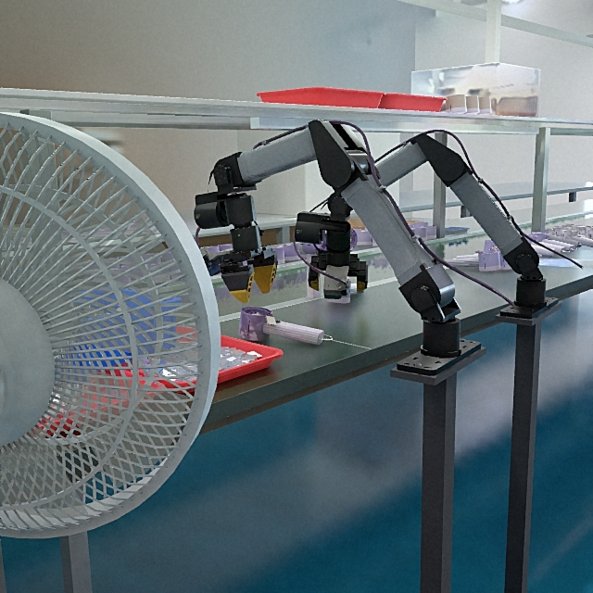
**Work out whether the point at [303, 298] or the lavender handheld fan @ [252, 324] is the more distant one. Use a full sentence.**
Given the point at [303, 298] and the lavender handheld fan @ [252, 324], the farther one from the lens is the point at [303, 298].

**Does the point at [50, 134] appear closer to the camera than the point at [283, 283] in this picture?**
Yes.

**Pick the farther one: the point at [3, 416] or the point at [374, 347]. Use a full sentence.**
Of the point at [3, 416] and the point at [374, 347], the more remote from the camera is the point at [374, 347].

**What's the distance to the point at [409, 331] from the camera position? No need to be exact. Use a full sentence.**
Judging by eye, the point at [409, 331] is 1.5m from the camera.

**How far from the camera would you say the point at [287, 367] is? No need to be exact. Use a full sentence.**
The point at [287, 367] has a depth from the camera of 1.2m.

